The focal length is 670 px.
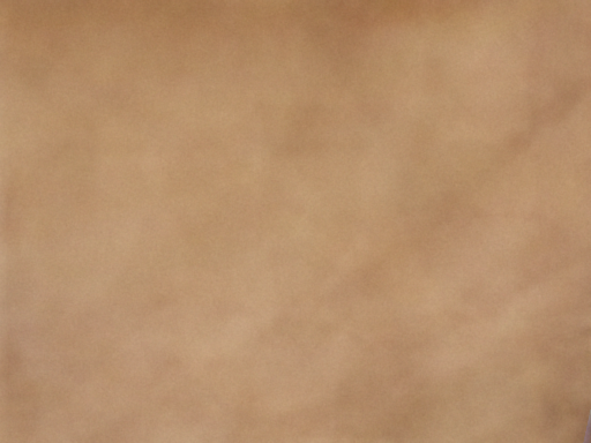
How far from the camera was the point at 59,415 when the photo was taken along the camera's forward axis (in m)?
0.07

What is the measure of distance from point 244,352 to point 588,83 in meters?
0.04

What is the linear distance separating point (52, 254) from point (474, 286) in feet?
0.14

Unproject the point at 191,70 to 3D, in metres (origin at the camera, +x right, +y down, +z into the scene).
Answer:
(-0.009, -0.012, 0.055)

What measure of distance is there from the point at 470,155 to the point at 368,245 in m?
0.01

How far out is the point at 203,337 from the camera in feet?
0.22

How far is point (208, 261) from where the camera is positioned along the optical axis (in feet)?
0.21

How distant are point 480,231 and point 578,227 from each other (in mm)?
11

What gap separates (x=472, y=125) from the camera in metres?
0.06

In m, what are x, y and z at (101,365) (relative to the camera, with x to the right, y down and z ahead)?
(-0.020, 0.015, 0.069)

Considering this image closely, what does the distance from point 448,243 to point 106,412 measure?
4.1 centimetres

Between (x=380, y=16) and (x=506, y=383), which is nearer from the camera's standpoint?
(x=380, y=16)

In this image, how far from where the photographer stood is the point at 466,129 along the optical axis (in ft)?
0.20

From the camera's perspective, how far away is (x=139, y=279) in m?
0.06

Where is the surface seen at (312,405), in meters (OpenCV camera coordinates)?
(0.002, 0.021, 0.075)

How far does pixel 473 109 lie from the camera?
6.1 cm

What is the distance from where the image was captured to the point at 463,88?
60 mm

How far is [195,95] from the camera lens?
0.06m
